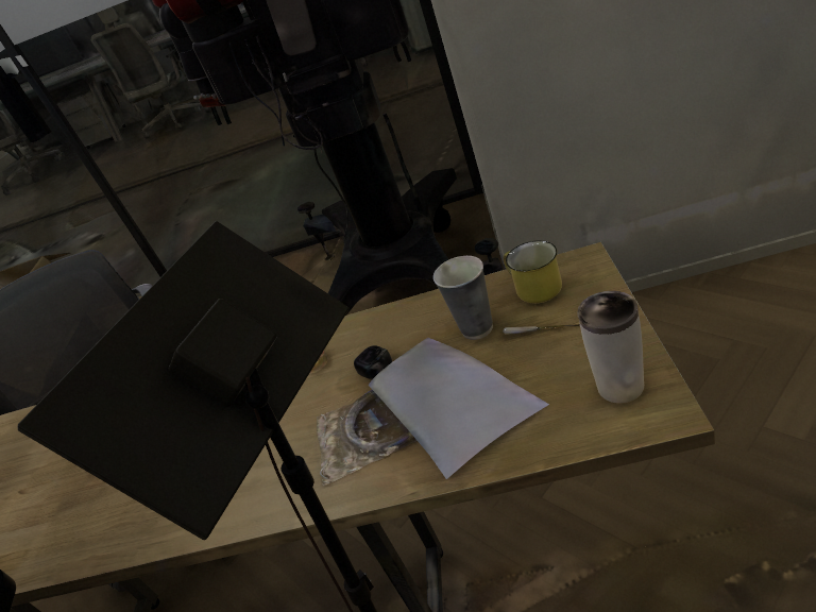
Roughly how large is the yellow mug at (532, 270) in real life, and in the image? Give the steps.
Actual size ≈ 11.9 cm
Endpoints: (527, 242), (538, 302)
Size in the image = √((538 - 527)² + (302 - 242)²) = 61 px
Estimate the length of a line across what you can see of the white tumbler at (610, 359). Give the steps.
Actual size ≈ 7.4 cm
Endpoints: (589, 363), (642, 355)
Size in the image = √((642 - 589)² + (363 - 355)²) = 54 px
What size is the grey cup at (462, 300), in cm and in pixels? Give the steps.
Actual size ≈ 15.5 cm
Endpoints: (455, 257), (469, 339)
Size in the image = √((469 - 455)² + (339 - 257)²) = 83 px
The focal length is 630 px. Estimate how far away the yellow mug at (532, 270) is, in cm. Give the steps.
Distance from the camera = focal length · actual size / size in the image = 630 · 11.9 / 61 = 122.9 cm
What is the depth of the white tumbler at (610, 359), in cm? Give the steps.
Distance from the camera = focal length · actual size / size in the image = 630 · 7.4 / 54 = 86.3 cm
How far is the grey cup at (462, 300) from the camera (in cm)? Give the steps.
Distance from the camera = focal length · actual size / size in the image = 630 · 15.5 / 83 = 117.7 cm
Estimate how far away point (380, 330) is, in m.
1.277
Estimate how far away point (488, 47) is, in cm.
168.5
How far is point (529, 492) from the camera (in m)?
1.672
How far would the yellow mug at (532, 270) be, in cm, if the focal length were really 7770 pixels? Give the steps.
Distance from the camera = focal length · actual size / size in the image = 7770 · 11.9 / 61 = 1515.8 cm
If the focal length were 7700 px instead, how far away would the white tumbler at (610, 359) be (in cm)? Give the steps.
Distance from the camera = focal length · actual size / size in the image = 7700 · 7.4 / 54 = 1055.2 cm
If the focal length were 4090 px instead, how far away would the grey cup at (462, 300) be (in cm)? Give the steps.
Distance from the camera = focal length · actual size / size in the image = 4090 · 15.5 / 83 = 763.8 cm
